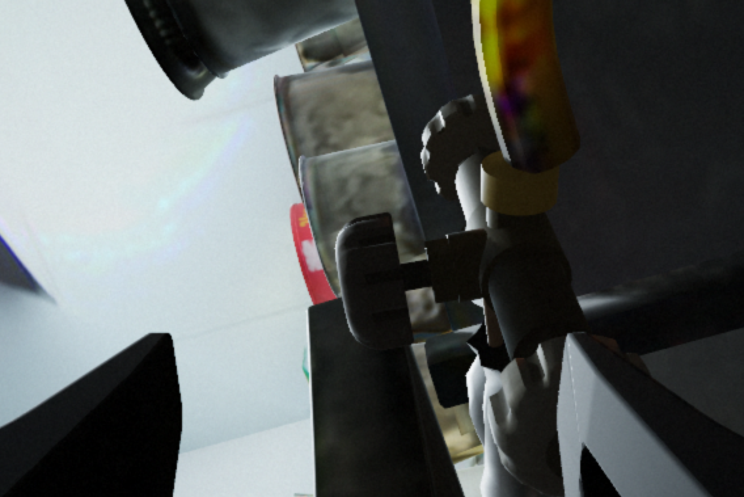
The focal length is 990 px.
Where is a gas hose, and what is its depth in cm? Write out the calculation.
Location: (510, 50)
Endpoints: (483, 91), (563, 75)
Span in the image = sqrt((563 - 483)^2 + (91 - 75)^2) = 82 px
Actual span: about 1.6 cm
Depth = focal length * actual span / span in the image = 990 * 1.6 / 82 = 19.3 cm
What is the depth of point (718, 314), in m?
0.471
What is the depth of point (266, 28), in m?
0.735
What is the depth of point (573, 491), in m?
0.117
